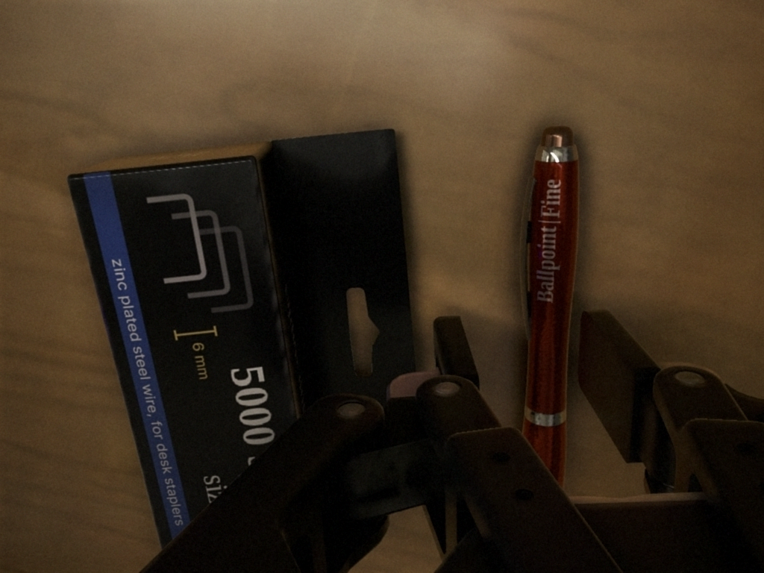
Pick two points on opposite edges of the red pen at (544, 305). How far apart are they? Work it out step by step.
Actual size ≈ 1.3 cm
Opposite edges: (522, 305), (571, 307)
Apparent size = sqrt((571 - 522)^2 + (307 - 305)^2) = 49 px
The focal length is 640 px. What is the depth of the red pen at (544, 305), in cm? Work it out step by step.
Depth = focal length * actual size / apparent size = 640 * 1.3 / 49 = 17.0 cm
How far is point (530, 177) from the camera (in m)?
0.16
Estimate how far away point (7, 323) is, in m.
0.18
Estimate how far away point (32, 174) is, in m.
0.16
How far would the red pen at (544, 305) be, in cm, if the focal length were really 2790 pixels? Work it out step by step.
Depth = focal length * actual size / apparent size = 2790 * 1.3 / 49 = 74.0 cm
